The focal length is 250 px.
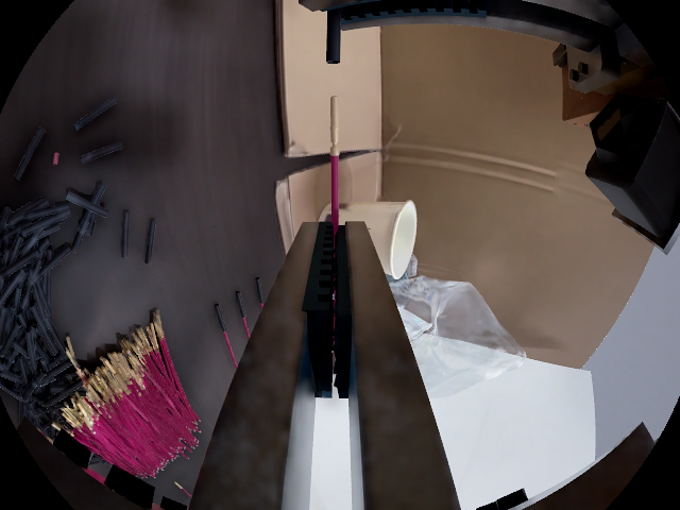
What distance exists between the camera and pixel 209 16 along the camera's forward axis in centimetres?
8.9

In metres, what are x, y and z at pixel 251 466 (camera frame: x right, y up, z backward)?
(-0.008, -0.018, -0.015)

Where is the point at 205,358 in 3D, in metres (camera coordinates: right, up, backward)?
(-0.099, -0.076, -0.157)

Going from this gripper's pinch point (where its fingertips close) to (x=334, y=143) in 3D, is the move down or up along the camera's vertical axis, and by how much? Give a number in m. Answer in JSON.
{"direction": "up", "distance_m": 0.030}

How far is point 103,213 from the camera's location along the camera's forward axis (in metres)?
0.076

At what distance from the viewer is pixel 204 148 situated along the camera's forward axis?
12.6 cm

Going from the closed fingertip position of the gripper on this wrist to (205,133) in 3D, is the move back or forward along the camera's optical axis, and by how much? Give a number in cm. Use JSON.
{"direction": "forward", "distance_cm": 4.5}

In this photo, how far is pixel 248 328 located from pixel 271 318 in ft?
0.600

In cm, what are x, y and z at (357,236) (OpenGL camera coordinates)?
(0.4, 0.5, -6.2)

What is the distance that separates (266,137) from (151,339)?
0.156 meters

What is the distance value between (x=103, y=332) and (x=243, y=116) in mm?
156

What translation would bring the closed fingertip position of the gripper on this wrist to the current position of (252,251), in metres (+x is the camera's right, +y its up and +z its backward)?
(-0.065, 0.004, -0.107)

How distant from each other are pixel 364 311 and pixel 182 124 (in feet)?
0.458

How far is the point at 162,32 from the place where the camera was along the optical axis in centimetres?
7.1

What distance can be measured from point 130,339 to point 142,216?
6.9cm

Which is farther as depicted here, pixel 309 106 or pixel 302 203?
pixel 302 203

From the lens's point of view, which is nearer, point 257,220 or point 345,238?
point 345,238

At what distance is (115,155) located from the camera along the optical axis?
0.079 m

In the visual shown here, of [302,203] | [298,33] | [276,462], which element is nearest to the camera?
[276,462]

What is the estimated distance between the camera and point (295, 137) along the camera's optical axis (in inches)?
7.32

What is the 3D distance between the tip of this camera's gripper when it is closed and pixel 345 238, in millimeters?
16

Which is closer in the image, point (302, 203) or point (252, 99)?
point (252, 99)

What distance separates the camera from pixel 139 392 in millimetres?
98

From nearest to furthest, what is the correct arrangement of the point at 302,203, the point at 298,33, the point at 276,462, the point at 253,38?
1. the point at 276,462
2. the point at 253,38
3. the point at 298,33
4. the point at 302,203

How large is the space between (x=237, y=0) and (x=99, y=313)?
20.6 centimetres

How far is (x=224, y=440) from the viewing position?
17mm

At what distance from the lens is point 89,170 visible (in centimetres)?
6.9
